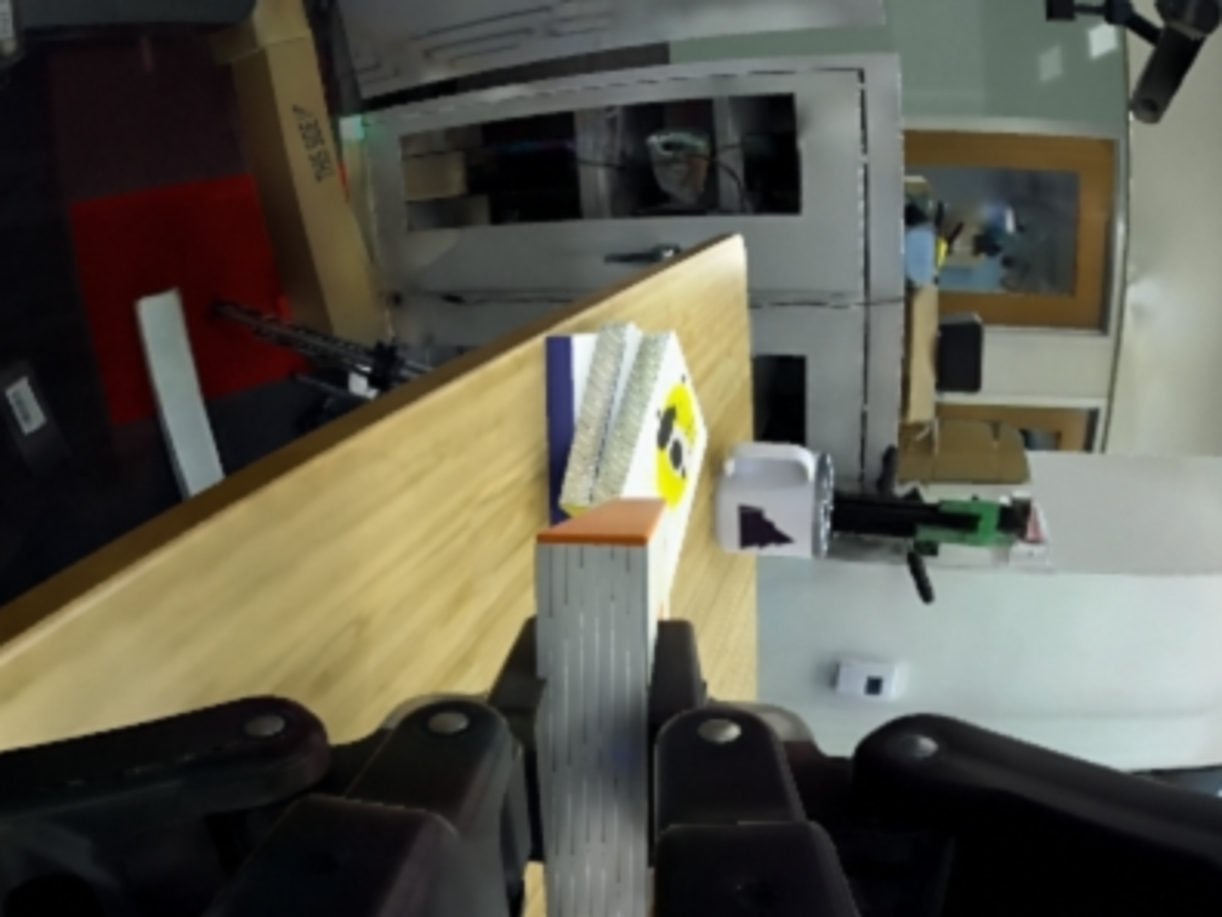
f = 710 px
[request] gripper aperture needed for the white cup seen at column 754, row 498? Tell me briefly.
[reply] Somewhere near 9.3 cm.
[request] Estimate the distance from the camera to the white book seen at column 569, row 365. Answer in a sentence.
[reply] I'd estimate 29.5 cm.
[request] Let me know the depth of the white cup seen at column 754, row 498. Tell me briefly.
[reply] Somewhere near 54.9 cm.
